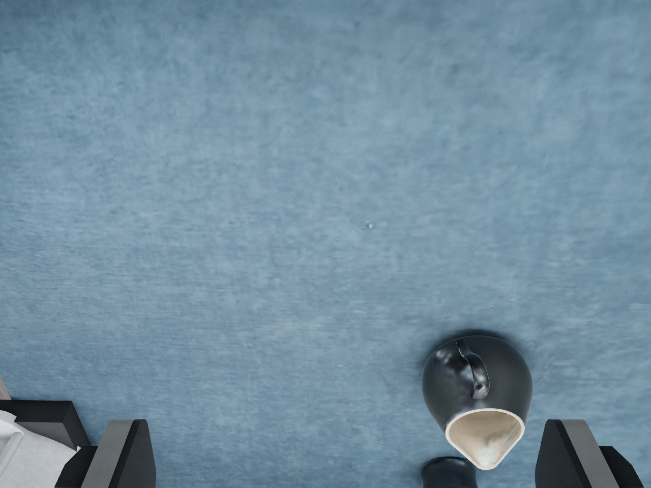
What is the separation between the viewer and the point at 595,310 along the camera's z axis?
0.500m

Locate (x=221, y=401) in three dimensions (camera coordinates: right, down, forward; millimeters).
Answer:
(-98, 149, 594)

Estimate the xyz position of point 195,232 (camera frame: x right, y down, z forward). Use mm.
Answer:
(-96, -8, 462)

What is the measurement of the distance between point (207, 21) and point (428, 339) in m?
0.308

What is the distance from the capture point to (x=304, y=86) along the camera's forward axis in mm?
385

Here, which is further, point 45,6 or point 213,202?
point 213,202

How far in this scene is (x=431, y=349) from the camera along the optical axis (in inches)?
21.13

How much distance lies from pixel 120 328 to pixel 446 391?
27.5 cm

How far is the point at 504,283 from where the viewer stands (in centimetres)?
48.5

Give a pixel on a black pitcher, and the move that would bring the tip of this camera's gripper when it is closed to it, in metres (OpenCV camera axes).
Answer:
[476,404], offset (0.109, 0.079, 0.332)

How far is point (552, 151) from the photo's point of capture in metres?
0.409

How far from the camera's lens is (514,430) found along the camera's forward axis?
0.511m

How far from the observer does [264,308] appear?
1.677 feet

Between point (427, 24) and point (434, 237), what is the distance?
157 mm

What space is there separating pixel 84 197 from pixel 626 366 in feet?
1.518

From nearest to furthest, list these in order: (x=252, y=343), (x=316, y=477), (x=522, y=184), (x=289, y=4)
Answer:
(x=289, y=4)
(x=522, y=184)
(x=252, y=343)
(x=316, y=477)

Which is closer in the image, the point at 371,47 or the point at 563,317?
the point at 371,47

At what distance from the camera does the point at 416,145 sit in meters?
0.409
